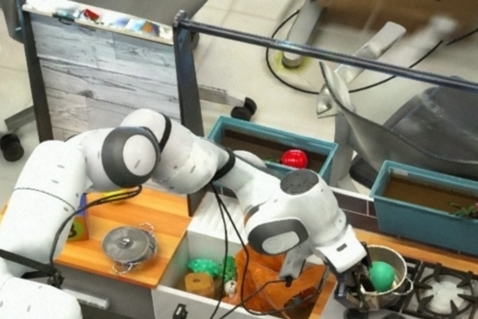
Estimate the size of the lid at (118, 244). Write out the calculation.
Actual size ≈ 9.8 cm
Edge pixels: (102, 244), (149, 244)
Apparent size = 149 - 102 = 47 px
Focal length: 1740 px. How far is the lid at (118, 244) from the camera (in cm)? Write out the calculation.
Depth = focal length · actual size / apparent size = 1740 · 9.8 / 47 = 362.8 cm
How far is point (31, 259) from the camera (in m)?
2.835
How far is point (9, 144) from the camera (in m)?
4.612
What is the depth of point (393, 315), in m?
3.424
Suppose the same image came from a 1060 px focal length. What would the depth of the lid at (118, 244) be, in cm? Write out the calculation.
Depth = focal length · actual size / apparent size = 1060 · 9.8 / 47 = 221.0 cm
